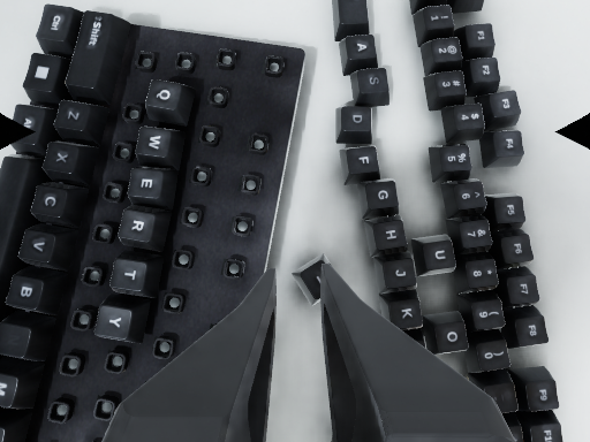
Distance of the black keycap near <357, 48> from camera < 4 inches? (yes/no)
no
does the spot at pixel <146, 279> exceed 10 inches in distance from the camera
(yes/no)
no
Depth estimate for the spot at pixel <437, 54>, please.
6.6 inches
Give an estimate of the distance between the black keycap near <357, 48> and the spot at pixel <323, 248>.
3.9 inches
For this image, determine the depth of the spot at pixel <425, 196>.
6.9 inches
I want the one farther from the camera, the spot at pixel <294, 130> or the spot at pixel <236, 257>.
the spot at pixel <294, 130>
